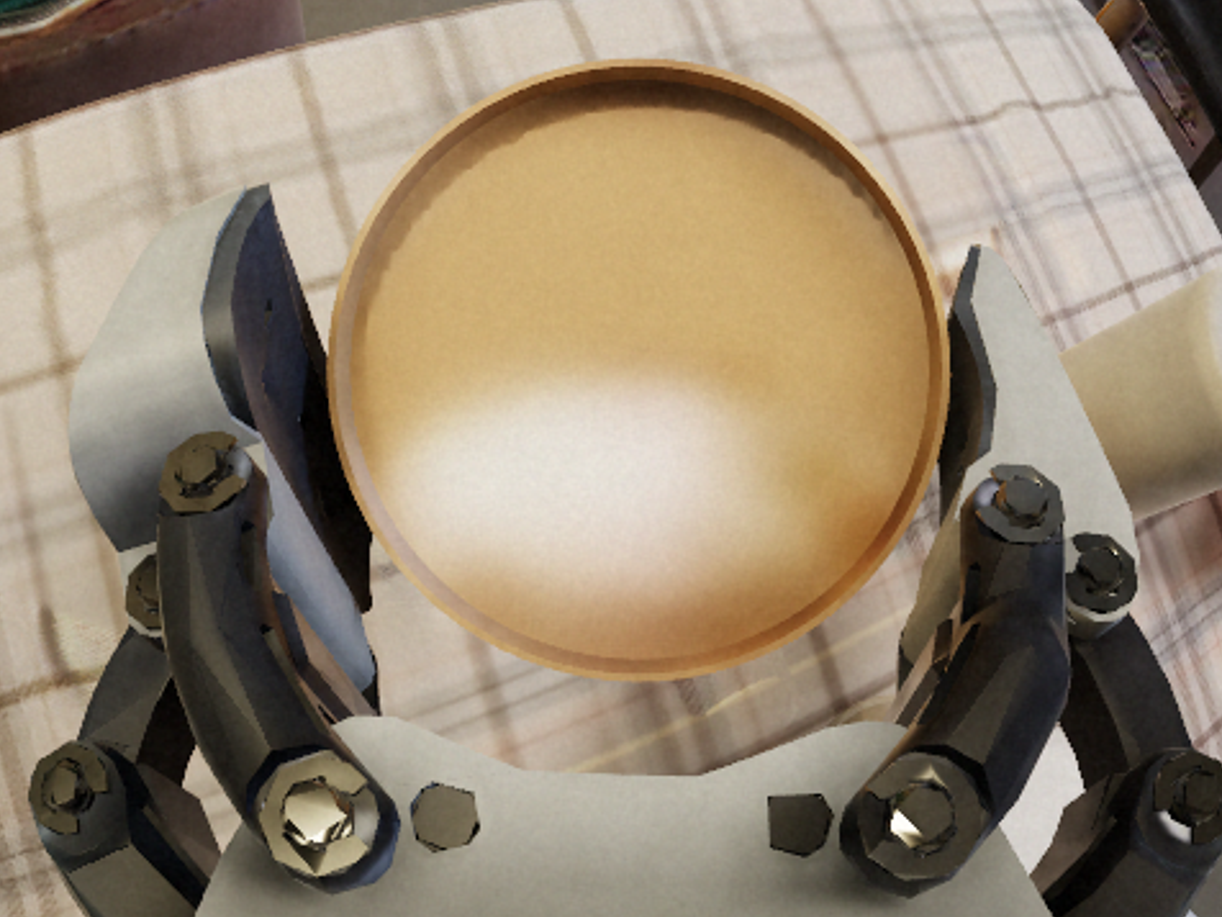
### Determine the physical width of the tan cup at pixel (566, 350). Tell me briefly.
7.6 centimetres, roughly.

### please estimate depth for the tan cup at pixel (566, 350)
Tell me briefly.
Close to 11.3 centimetres.

